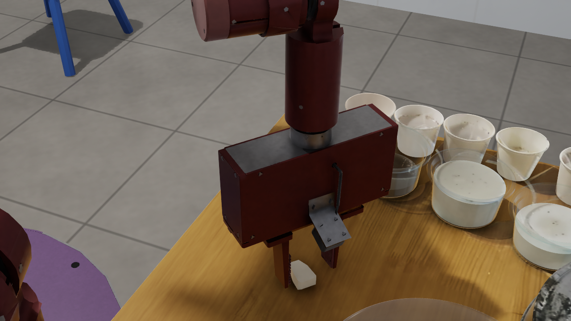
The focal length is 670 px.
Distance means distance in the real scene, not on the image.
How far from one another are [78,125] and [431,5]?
129.7 cm

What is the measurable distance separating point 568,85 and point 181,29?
49.28 inches

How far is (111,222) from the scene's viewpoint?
150.1cm

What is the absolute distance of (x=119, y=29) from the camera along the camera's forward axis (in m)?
2.277

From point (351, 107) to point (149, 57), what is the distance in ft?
4.390

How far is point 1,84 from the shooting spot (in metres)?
1.979

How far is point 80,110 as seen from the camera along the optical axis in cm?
186.8

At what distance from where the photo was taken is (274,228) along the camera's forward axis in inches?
23.74

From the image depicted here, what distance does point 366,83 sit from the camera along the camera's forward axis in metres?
2.002

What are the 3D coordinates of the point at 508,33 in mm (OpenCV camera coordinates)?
(761, -432, 2278)

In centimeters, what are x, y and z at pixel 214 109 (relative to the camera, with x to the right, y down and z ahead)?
(-19.9, -14.4, 188.0)

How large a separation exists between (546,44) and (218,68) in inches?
42.81

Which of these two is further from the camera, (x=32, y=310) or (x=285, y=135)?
(x=285, y=135)

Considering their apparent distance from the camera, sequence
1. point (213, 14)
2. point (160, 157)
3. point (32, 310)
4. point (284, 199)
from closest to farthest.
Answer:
point (32, 310) < point (213, 14) < point (284, 199) < point (160, 157)

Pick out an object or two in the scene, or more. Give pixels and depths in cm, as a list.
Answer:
- small white block (302,272): 69.8 cm
- clear tub (472,201): 73.1 cm
- white cup (526,157): 81.0 cm

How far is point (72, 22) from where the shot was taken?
231.5cm

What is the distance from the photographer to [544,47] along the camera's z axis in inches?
86.58

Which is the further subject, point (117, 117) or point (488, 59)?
point (488, 59)
